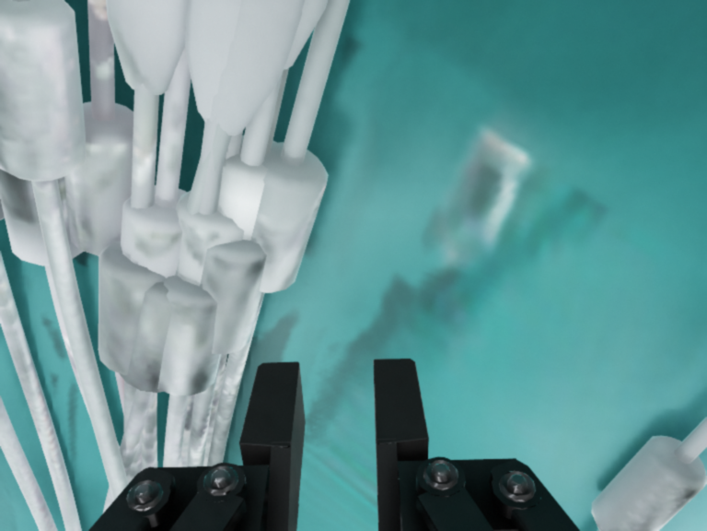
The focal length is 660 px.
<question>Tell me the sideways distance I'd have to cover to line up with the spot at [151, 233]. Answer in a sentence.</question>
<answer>My estimate is 39 mm left.</answer>
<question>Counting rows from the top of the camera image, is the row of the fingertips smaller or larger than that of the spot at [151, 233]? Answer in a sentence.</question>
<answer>The row number is larger for the fingertips.</answer>
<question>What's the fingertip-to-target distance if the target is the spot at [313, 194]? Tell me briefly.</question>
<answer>39 mm away.</answer>
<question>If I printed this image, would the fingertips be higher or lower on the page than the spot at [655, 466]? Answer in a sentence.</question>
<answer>The fingertips are higher in the image.</answer>
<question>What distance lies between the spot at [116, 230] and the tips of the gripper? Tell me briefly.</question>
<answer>61 mm in a straight line.</answer>
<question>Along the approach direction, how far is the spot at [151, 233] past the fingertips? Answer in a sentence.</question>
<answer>I'd say 27 mm.</answer>
